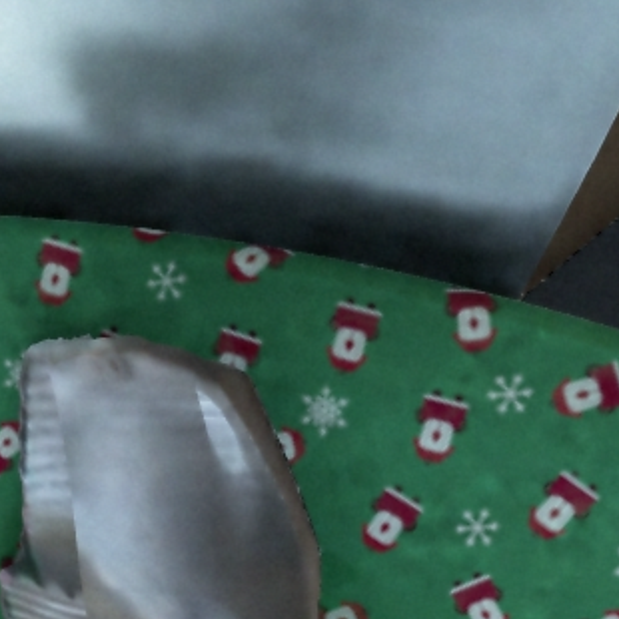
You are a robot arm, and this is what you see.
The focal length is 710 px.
Pixel x=188, y=120 or pixel x=264, y=198, farther from camera?
Pixel x=264, y=198.
For this image, is the camera closer to pixel x=6, y=586 or not, when compared with pixel x=138, y=424? (Y/N)
N.
Nearer to camera: pixel x=350, y=180, or pixel x=158, y=526?
Pixel x=158, y=526.
